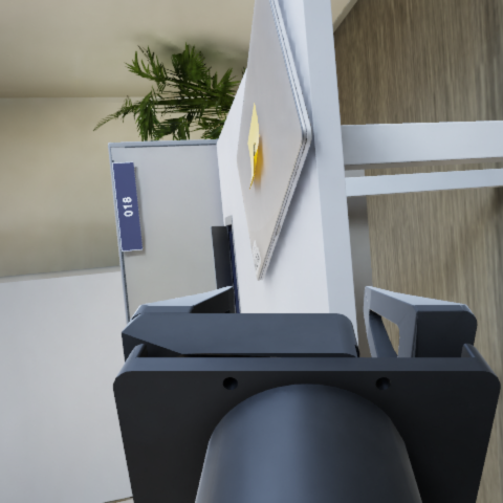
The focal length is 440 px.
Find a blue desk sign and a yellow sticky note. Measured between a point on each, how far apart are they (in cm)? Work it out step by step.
Blue desk sign: at (129, 202), depth: about 110.4 cm
Yellow sticky note: at (255, 132), depth: about 52.9 cm
Difference across the image: about 36.3 cm
Depth difference = 110.4 - 52.9 = 57.5 cm
Straight-line distance = sqrt(difference across the image^2 + depth difference^2) = sqrt(36.3^2 + 57.5^2) = 68.0 cm
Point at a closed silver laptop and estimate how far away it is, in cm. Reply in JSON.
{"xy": [268, 41], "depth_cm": 42.3}
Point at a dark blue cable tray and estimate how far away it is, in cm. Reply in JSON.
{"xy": [235, 279], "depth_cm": 110.2}
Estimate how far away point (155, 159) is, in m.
1.129
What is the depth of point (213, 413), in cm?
11.8
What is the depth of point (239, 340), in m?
0.130
